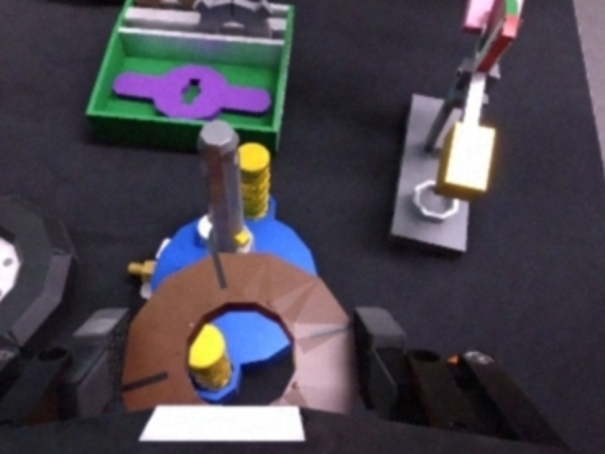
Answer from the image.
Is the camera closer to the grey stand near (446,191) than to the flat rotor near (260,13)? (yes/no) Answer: Yes
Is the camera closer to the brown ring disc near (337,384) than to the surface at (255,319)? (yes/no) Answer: Yes
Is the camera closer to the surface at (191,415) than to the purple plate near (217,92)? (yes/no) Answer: Yes
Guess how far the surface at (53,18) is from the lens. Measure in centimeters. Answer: The surface at (53,18) sits about 40.8 centimeters away.
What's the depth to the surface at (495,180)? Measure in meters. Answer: 0.350 meters, roughly.
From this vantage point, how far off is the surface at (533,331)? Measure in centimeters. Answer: I'd say 29.1 centimeters.
